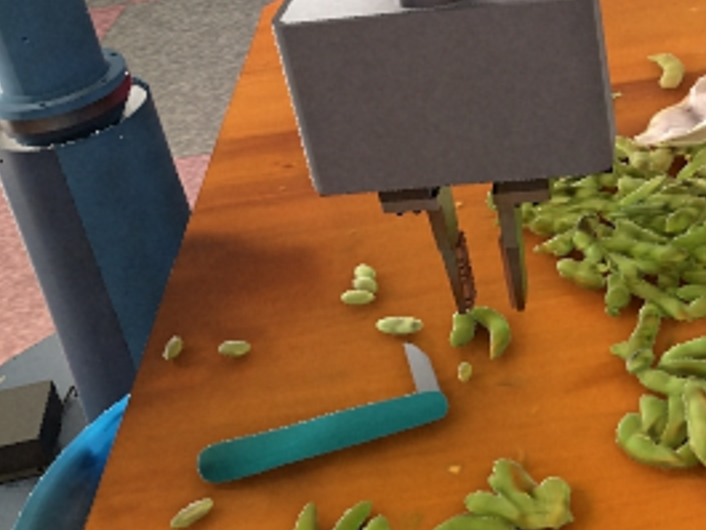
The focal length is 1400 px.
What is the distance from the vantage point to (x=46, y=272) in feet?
4.654

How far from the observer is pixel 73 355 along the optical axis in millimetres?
1473

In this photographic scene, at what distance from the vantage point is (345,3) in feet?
1.979

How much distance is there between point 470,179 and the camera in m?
0.616

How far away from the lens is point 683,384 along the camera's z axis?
63.5cm

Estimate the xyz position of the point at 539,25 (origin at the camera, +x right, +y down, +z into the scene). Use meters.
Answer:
(0.076, -0.099, 0.568)

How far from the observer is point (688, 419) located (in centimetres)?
60.6

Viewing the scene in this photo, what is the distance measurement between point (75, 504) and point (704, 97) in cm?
49.1

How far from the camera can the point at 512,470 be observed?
2.009 ft

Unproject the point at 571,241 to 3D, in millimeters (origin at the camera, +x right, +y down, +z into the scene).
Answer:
(120, -13, 761)

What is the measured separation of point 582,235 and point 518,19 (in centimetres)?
20.5

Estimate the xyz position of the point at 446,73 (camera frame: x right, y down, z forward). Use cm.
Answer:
(3.9, -8.1, 58.9)

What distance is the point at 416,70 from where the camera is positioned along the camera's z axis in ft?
1.941

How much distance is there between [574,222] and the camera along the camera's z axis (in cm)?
77.4
